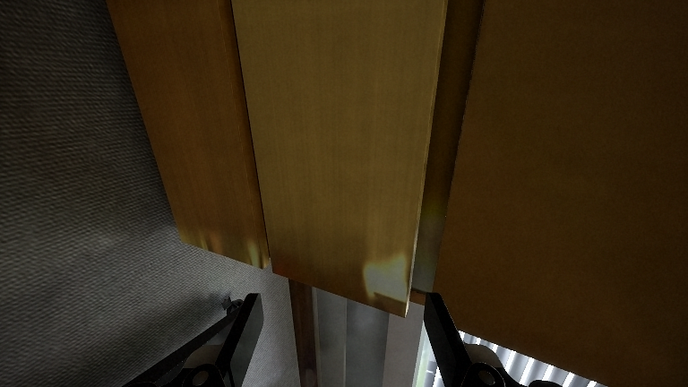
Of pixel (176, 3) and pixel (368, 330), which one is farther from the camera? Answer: Pixel (368, 330).
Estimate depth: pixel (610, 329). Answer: About 20.6 centimeters.
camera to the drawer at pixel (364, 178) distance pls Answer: About 25.7 centimeters.
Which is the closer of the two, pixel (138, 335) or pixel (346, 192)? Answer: Pixel (346, 192).
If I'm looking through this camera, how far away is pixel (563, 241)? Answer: About 19.9 centimeters.
